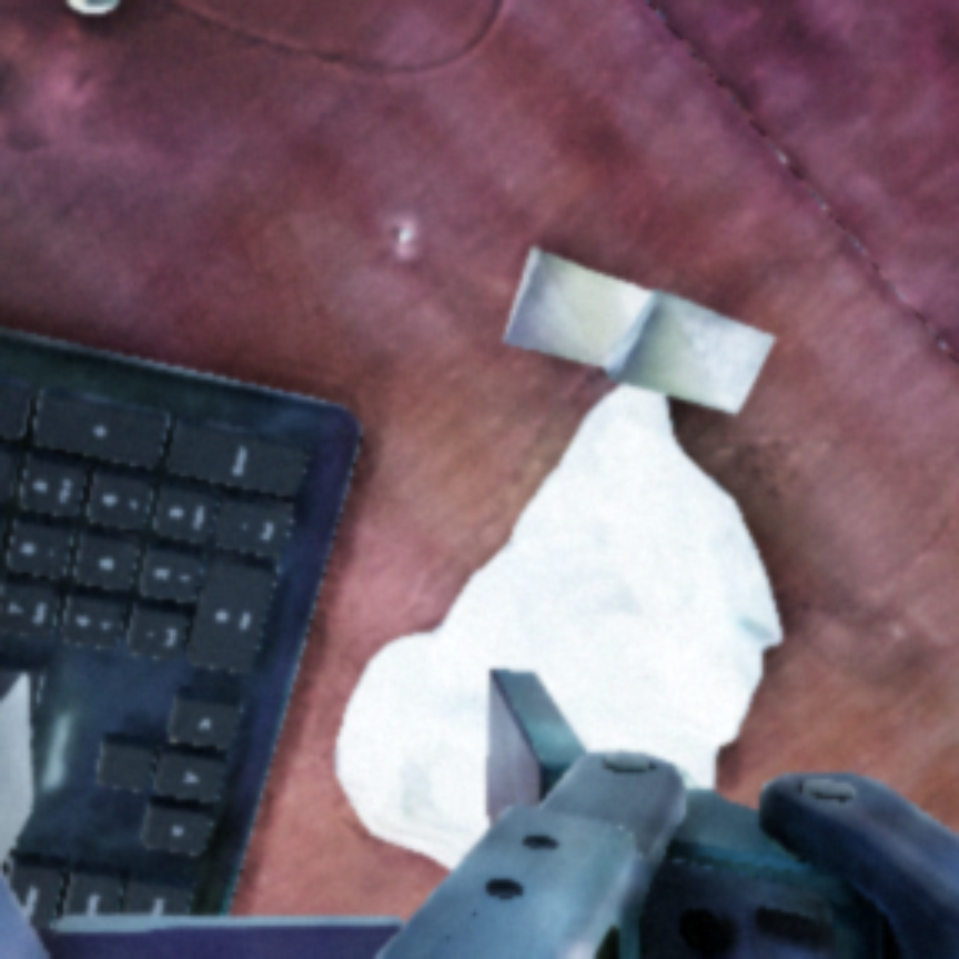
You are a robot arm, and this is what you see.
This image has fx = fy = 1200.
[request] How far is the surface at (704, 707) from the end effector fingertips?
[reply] The gap between the jaw tips and the surface at (704, 707) is about 23 centimeters.
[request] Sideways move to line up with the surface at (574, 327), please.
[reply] Measured sideways from the fingers, the position of the surface at (574, 327) is 8 centimeters to the right.
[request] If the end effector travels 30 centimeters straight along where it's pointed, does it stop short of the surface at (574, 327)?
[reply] nope
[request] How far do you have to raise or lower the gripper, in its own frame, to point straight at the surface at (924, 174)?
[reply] In the end effector's frame, the vertical correction needed to align with the surface at (924, 174) is 10 centimeters up.
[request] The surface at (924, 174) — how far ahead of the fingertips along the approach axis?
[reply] Projected onto the approach axis, the distance from the fingertips to the surface at (924, 174) comes to 18 centimeters.
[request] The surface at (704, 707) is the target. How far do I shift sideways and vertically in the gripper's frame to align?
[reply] Aligning the claw with the surface at (704, 707) in the gripper's frame takes 13 centimeters to the right and 6 centimeters down.
